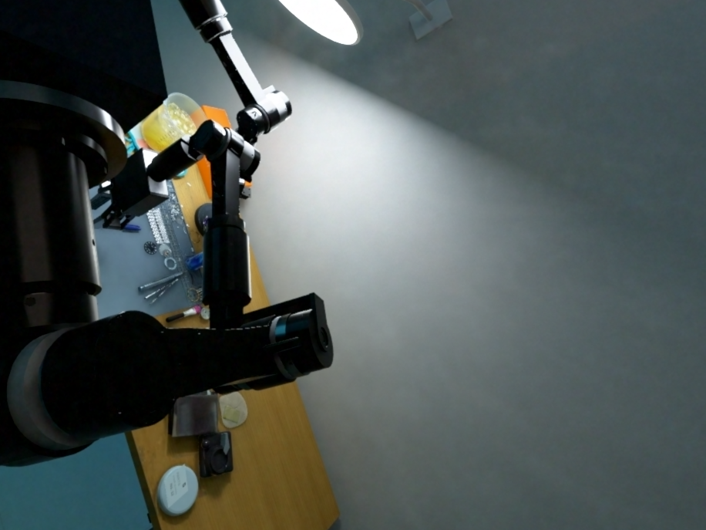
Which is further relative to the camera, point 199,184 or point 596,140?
point 199,184

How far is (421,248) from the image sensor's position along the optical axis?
108.5 cm

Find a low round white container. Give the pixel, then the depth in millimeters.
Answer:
[178, 486], 893 millimeters

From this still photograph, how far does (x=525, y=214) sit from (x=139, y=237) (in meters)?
0.866

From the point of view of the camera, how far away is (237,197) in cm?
70.3

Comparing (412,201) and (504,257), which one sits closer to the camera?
(504,257)

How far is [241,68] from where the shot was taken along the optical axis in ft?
2.715

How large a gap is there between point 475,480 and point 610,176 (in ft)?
2.475

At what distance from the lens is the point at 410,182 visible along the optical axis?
1081 mm

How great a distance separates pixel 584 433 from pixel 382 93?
0.898 m

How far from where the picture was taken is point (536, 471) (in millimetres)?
1012

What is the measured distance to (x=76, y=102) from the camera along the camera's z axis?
35.1cm

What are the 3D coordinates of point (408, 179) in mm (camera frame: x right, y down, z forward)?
(135, -210, 1082)

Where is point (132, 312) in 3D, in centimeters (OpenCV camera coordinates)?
(-16.3, 3.5, 32.8)

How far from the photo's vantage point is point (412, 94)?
1.054m

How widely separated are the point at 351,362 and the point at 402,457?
0.278m

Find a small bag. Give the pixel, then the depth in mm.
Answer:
(229, 404), 1061 mm

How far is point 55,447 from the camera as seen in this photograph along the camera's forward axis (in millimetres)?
311

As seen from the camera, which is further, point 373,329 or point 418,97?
point 373,329
